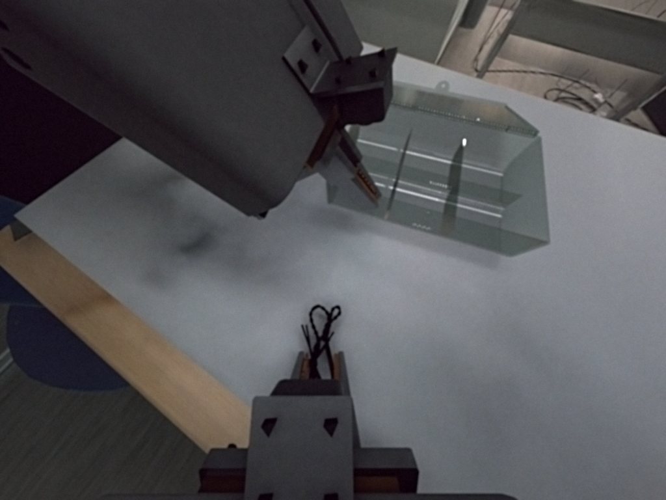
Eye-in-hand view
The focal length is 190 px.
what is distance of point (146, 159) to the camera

236 millimetres from the camera.

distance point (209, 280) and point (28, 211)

approx 226 millimetres

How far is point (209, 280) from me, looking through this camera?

Its depth is about 182 millimetres.

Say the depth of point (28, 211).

Roughly 209 millimetres.

